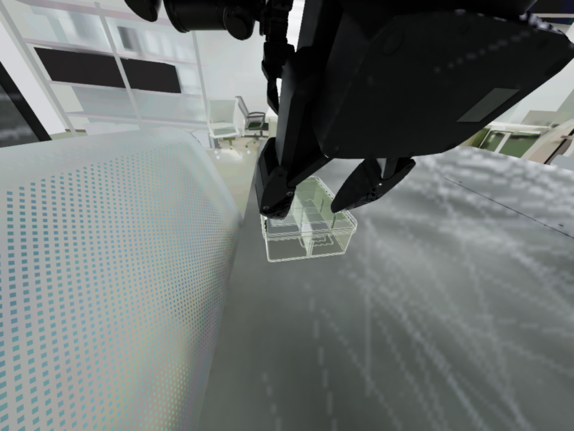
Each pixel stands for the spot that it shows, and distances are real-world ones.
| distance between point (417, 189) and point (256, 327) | 19.3 inches |
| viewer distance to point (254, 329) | 6.4 inches |
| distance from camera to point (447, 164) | 25.9 inches |
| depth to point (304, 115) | 3.2 inches |
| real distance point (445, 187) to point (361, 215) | 12.8 inches |
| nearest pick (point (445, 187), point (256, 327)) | point (256, 327) |
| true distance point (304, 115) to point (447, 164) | 33.2 inches |
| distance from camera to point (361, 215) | 13.1 inches |
